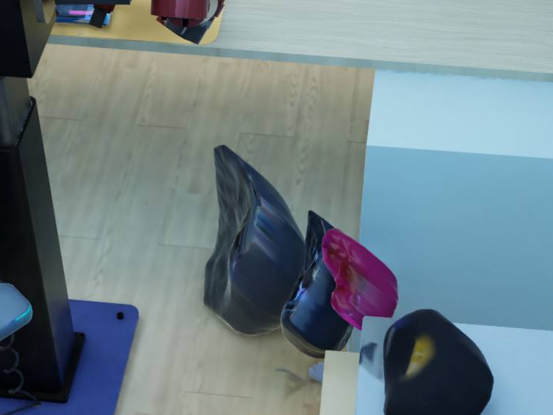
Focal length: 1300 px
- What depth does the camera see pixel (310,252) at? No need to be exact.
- Close to 2.7 m.
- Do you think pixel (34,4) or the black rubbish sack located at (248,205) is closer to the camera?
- It looks like pixel (34,4) is nearer.
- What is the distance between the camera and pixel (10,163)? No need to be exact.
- That's 2.5 m.
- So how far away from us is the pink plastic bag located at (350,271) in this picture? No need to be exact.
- Around 2.6 m.
